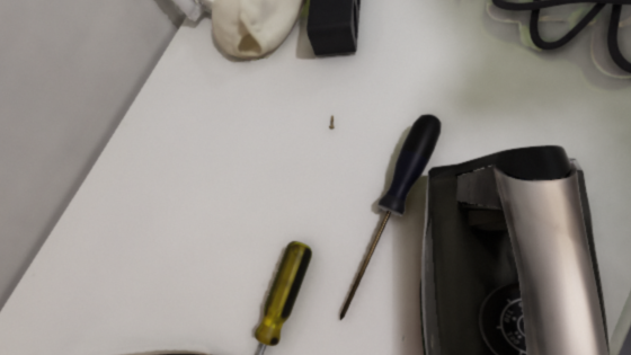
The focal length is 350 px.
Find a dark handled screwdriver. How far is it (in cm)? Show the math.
Position in the image: (418, 157)
Edge pixels: (340, 319), (433, 115)
Apparent span = √((433 − 340)² + (319 − 115)²) = 224 px
Actual span ≈ 18.8 cm
Depth = focal length × actual span ÷ apparent span = 350 × 18.8 ÷ 224 = 29.4 cm
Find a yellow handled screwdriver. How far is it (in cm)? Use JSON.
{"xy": [289, 278], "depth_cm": 29.6}
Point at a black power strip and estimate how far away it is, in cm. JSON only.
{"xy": [332, 0], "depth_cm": 34.0}
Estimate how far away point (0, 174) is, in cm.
35.3
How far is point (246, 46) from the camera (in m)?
0.389
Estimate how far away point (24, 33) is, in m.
0.322
